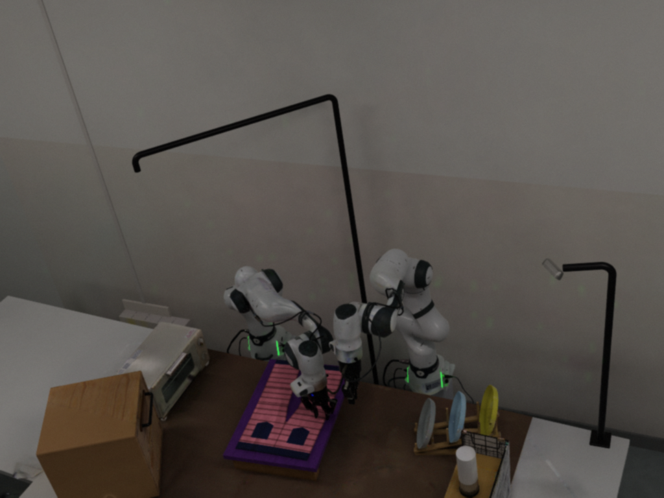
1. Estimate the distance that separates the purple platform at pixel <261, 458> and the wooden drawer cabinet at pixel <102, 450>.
0.56 m
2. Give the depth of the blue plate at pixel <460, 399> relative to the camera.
3.01 m
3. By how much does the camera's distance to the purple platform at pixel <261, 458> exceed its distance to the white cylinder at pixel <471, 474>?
0.39 m
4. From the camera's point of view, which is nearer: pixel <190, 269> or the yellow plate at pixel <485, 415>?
the yellow plate at pixel <485, 415>
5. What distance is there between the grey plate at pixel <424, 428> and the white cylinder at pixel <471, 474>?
0.47 m
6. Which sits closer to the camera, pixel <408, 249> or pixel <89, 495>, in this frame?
pixel <89, 495>
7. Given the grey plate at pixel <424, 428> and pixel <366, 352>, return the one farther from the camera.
pixel <366, 352>
